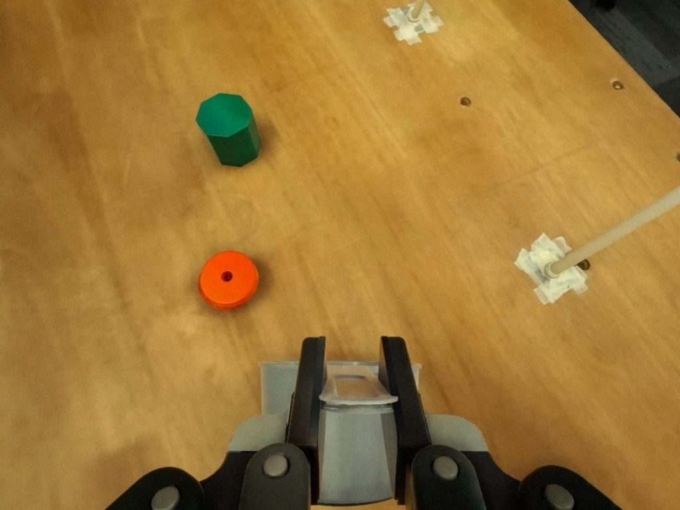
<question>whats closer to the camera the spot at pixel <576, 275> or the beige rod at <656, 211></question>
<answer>the beige rod at <656, 211></answer>
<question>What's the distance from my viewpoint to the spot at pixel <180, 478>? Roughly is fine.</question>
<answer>3 in</answer>
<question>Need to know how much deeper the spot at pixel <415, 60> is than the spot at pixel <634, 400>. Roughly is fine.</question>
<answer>4 in</answer>
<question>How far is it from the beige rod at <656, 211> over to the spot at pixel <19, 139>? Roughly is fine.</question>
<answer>17 in</answer>
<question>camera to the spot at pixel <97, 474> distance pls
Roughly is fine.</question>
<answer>9 in</answer>
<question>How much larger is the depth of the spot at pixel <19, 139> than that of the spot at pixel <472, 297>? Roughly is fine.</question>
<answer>2 in</answer>
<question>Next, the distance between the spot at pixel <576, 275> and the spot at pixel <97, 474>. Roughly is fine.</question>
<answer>13 in</answer>
